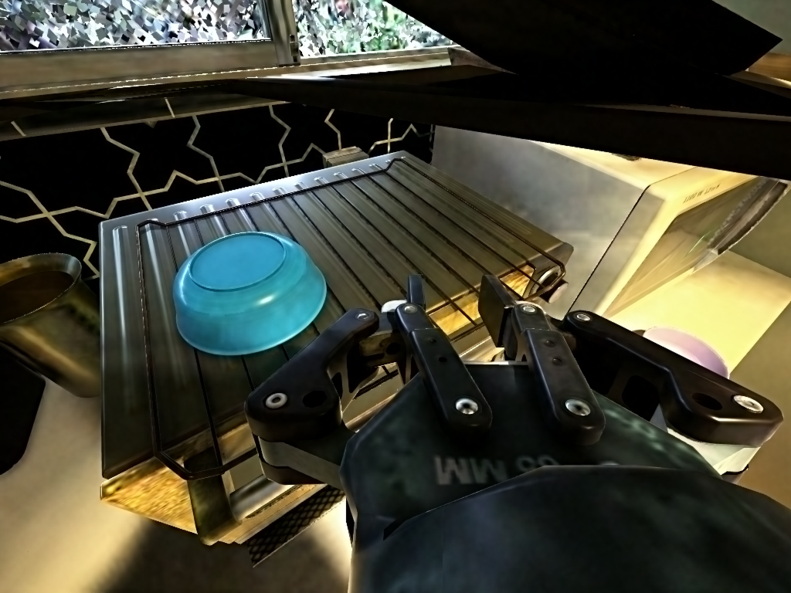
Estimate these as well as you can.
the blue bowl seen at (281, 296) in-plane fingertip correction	4 inches to the left / 1 inch down
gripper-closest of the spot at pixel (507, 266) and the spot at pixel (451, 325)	The spot at pixel (451, 325)
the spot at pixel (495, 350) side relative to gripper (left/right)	Right
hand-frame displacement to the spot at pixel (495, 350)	2 inches to the right, 3 inches down, 2 inches forward
